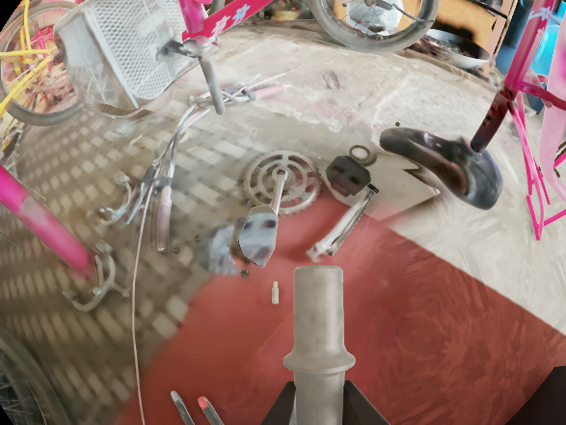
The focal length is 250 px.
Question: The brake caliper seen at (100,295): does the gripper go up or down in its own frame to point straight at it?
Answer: down

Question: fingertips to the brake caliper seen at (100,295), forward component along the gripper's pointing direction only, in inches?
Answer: 8.9 inches

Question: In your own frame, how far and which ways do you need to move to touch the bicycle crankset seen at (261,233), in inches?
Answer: left by 2.6 inches, up by 0.1 inches, forward by 10.1 inches

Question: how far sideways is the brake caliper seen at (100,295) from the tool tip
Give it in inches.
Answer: left by 14.5 inches

